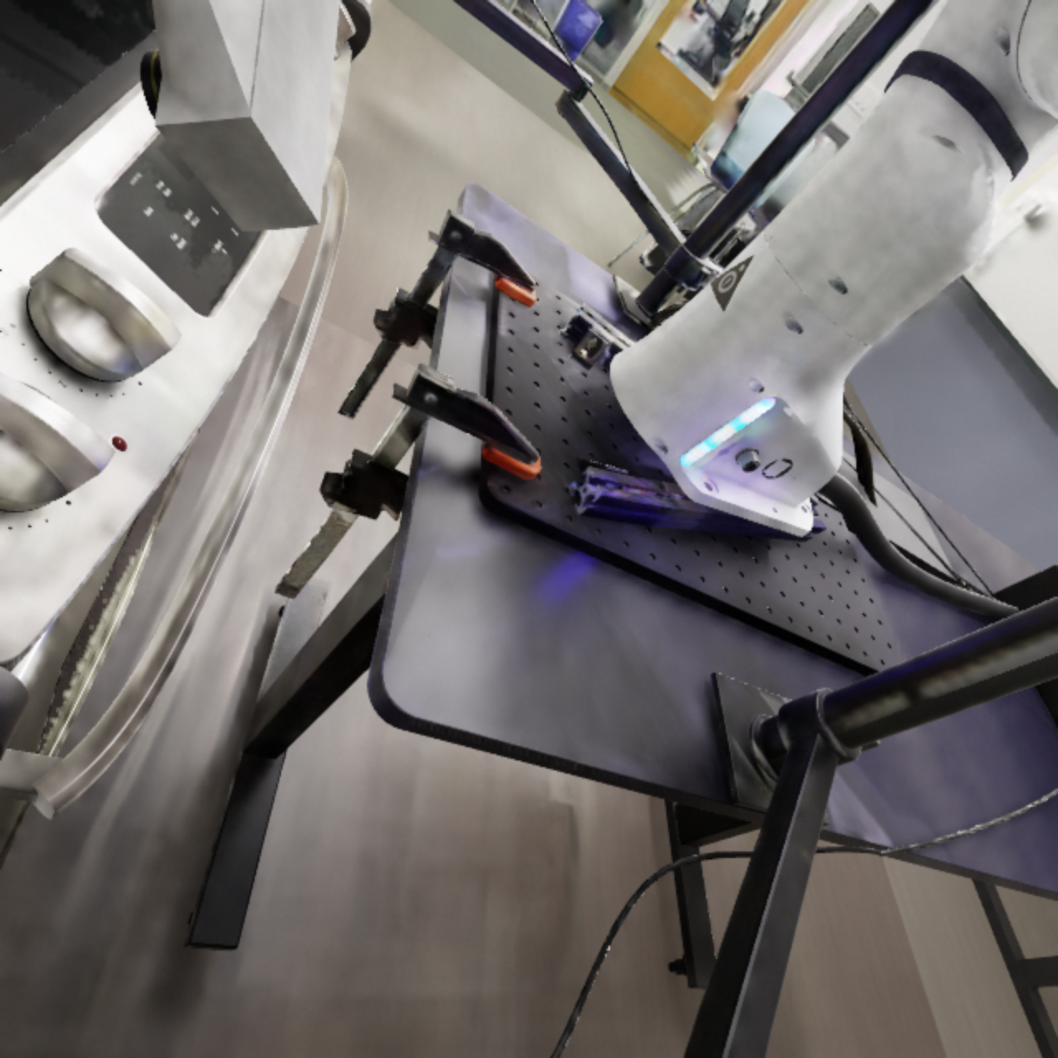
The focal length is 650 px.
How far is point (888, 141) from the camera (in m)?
0.368
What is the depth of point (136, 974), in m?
0.871
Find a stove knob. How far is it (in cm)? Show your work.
Location: (81, 331)
Edge pixels: (58, 356), (132, 282)
Apparent size = √((132 − 58)² + (356 − 282)²) = 105 px
Real size ≈ 4.4 cm
Distance from the camera = focal length × real size ÷ apparent size = 650 × 4.4 ÷ 105 = 27.2 cm
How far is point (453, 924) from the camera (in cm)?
114.2
